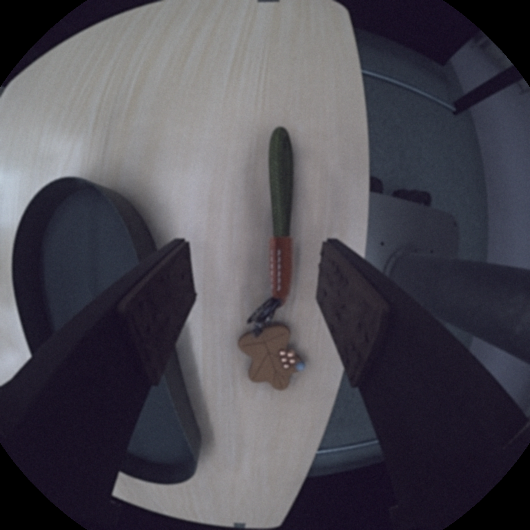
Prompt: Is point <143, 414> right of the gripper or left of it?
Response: left

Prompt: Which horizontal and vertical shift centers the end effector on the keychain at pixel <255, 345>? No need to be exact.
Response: left 0 cm / down 7 cm

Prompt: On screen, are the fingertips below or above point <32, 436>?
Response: above

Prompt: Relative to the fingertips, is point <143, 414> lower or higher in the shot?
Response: lower

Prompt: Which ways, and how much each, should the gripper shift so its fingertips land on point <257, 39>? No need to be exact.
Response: left 0 cm / up 17 cm / forward 11 cm

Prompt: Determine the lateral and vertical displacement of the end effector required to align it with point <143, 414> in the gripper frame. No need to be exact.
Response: left 11 cm / down 15 cm

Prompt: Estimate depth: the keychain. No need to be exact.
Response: 14 cm

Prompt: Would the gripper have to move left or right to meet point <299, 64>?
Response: right

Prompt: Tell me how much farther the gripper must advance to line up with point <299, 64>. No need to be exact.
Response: 10 cm

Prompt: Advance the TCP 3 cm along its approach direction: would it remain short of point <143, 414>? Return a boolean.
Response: false

